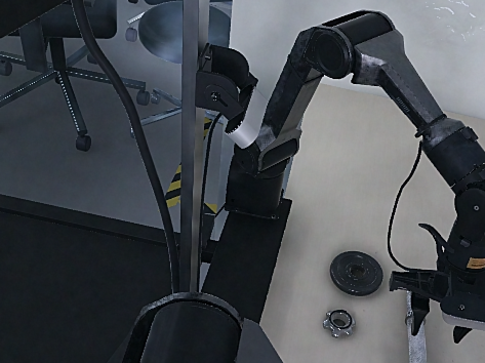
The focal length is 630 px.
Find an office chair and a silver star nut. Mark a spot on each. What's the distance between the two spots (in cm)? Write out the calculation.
Office chair: pixel (56, 26), depth ≈ 215.4 cm
Silver star nut: pixel (330, 323), depth ≈ 99.4 cm
Offset in the image plane ≈ 120.5 cm
Depth offset = 215.4 − 99.4 = 116.0 cm
Total distance = √(offset in the image plane² + depth offset²) = √(120.5² + 116.0²) = 167.3 cm
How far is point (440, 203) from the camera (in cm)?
125.5
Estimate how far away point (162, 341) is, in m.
0.397
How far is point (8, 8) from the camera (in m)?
0.421
